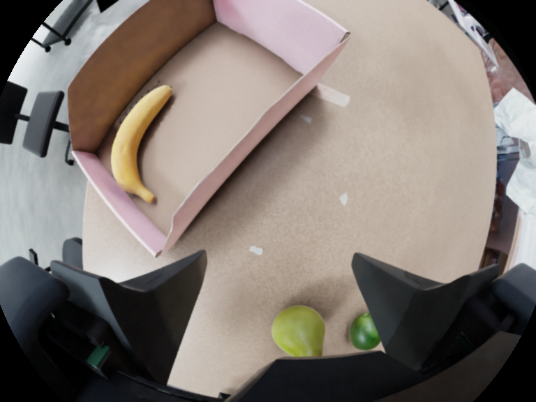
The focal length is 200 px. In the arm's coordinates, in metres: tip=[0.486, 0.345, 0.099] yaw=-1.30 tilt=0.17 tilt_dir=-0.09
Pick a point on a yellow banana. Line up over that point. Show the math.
Yellow banana: at (123, 168)
Where the gripper would land: (267, 219)
Offset right in the image ≈ -0.185 m
Offset up in the image ≈ 0.063 m
Image right, in the arm's axes = (cos(yaw), sin(yaw)) = (cos(-1.30), sin(-1.30)) = (0.267, -0.964)
Image up, in the arm's axes = (-sin(yaw), cos(yaw)) = (0.964, 0.267)
Move = offset right * image right + offset up * image up = -0.185 * (0.267, -0.964) + 0.063 * (0.964, 0.267) = (0.011, 0.195) m
New position = tip + move = (0.486, 0.345) + (0.011, 0.195) = (0.497, 0.540) m
Distance to move = sqrt(0.011^2 + 0.195^2) = 0.195 m
Already lined up (within 0.02 m)? 0.195 >= 0.02, so no
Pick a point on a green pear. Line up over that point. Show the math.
Green pear: at (289, 327)
Where the gripper would land: (267, 219)
Offset right in the image ≈ 0.029 m
Offset up in the image ≈ -0.132 m
Image right, in the arm's axes = (cos(yaw), sin(yaw)) = (cos(-1.30), sin(-1.30)) = (0.267, -0.964)
Image up, in the arm's axes = (-sin(yaw), cos(yaw)) = (0.964, 0.267)
Move = offset right * image right + offset up * image up = 0.029 * (0.267, -0.964) + (-0.132) * (0.964, 0.267) = (-0.120, -0.063) m
New position = tip + move = (0.486, 0.345) + (-0.120, -0.063) = (0.366, 0.282) m
Distance to move = sqrt((-0.120)^2 + (-0.063)^2) = 0.136 m
Already lined up (within 0.02 m)? 0.136 >= 0.02, so no
